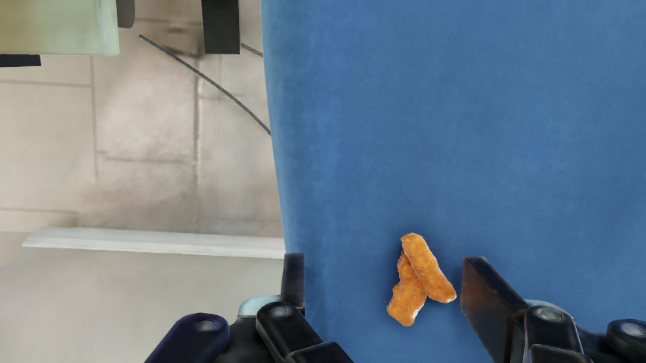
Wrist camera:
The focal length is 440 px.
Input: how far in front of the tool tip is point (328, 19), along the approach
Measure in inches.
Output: Looks like 0.5 in.
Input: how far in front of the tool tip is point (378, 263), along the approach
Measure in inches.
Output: Looks like 0.5 in.
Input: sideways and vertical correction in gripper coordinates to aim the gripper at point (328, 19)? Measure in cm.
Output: Shift 2.0 cm to the left and 9.4 cm up.
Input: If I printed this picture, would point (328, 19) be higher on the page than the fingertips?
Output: Yes.
